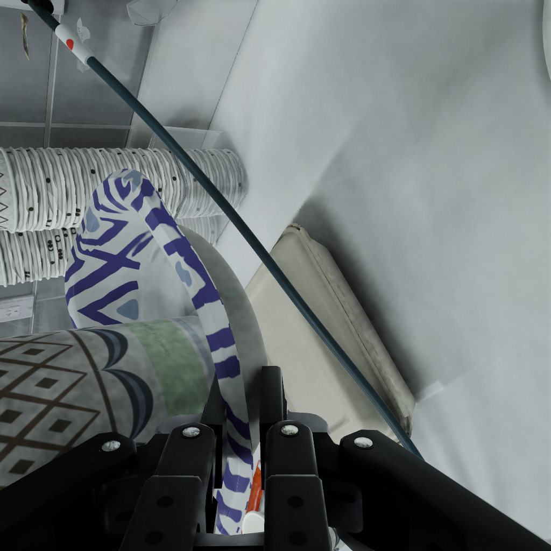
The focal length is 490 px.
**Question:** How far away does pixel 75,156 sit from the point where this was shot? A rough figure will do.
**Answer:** About 21 in.

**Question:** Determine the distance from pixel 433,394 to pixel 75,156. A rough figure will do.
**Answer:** About 17 in.

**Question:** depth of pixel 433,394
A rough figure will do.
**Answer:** About 17 in.

